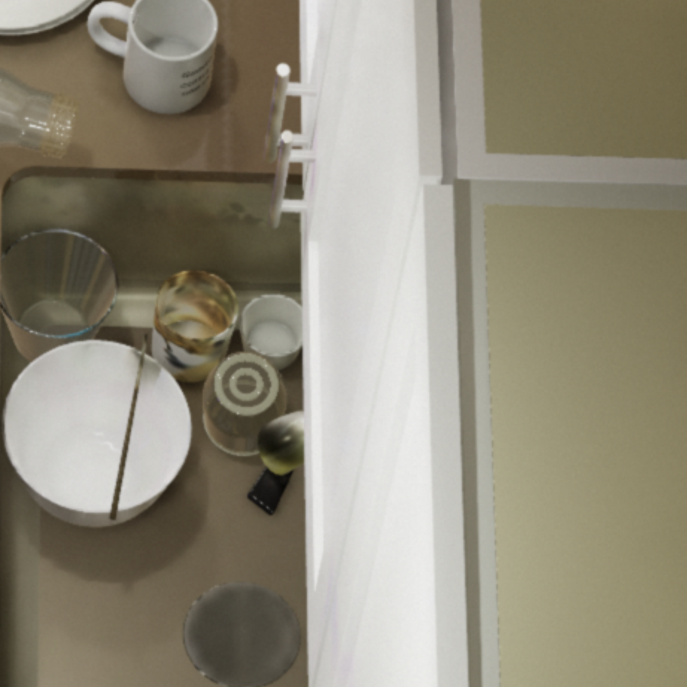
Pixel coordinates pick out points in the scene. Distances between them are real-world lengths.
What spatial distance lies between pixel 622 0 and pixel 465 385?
292 mm

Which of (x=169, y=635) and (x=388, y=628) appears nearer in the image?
(x=388, y=628)

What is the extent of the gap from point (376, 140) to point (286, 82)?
41.6 centimetres

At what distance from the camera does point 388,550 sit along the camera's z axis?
3.217m

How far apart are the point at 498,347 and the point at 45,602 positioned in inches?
66.72

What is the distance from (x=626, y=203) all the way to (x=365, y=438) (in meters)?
0.368

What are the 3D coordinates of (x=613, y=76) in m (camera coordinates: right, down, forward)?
(0.166, -0.164, 3.034)

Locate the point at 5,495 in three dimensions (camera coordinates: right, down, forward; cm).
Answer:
(-31.6, 14.2, 461.3)

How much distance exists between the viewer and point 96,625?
14.989 ft

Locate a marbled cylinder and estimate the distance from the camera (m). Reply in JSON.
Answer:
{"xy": [212, 315], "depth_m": 4.703}

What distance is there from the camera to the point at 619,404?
292.7cm

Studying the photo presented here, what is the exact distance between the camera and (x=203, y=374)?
4687 millimetres

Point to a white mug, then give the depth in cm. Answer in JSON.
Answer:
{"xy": [179, 60], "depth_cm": 449.7}

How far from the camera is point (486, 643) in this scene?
284.4 centimetres

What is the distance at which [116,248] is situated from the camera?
4.681m

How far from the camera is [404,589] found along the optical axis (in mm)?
3107

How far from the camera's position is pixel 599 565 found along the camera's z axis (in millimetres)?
2875
